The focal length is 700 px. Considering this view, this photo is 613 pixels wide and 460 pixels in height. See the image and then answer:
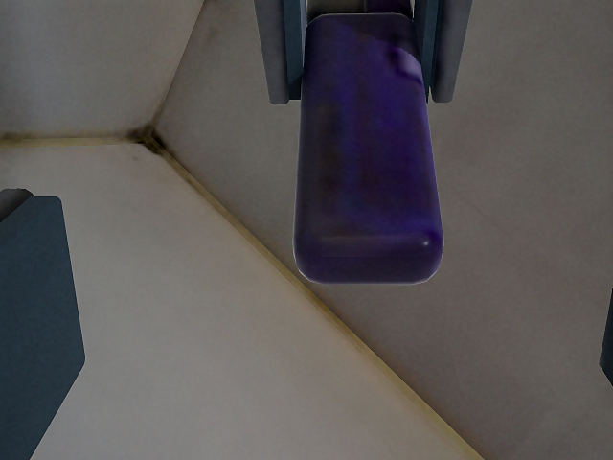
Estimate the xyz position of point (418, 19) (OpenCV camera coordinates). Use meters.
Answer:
(0.022, -0.042, 0.140)

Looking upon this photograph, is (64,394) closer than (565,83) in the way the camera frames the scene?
Yes

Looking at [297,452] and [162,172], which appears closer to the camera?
[297,452]

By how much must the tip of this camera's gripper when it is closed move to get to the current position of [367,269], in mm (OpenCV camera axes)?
(6, 0, 26)

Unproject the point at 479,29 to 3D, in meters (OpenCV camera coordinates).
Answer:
(0.096, -0.112, 0.390)

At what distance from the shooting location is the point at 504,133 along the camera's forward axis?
390 mm

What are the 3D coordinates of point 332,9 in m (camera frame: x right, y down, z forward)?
(0.006, -0.046, 0.147)

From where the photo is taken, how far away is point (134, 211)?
469 mm

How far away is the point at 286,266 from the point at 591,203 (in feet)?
0.69

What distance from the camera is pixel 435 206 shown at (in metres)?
0.11

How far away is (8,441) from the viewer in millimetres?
64

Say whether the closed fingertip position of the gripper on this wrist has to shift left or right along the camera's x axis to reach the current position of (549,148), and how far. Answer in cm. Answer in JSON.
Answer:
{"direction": "right", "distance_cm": 12.7}

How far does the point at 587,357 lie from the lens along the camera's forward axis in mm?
381

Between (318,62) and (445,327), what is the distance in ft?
1.05

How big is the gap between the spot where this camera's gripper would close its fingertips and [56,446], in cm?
26.3

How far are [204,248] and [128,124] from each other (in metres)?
0.13

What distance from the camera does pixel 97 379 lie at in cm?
34.1

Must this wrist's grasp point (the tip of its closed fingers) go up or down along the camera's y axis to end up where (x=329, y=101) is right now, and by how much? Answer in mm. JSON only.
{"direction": "up", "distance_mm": 29}

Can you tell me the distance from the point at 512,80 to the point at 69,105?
0.29 metres

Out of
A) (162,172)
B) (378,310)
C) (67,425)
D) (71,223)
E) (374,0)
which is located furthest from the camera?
(162,172)

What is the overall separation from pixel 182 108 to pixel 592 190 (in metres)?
0.30

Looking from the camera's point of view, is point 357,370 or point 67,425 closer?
point 67,425

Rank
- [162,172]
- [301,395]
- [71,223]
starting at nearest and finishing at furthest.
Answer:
[301,395] < [71,223] < [162,172]

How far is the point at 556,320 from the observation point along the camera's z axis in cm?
38.8

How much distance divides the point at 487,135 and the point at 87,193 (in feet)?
0.84

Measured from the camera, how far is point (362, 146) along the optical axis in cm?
11.8

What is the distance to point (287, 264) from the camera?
49.3cm
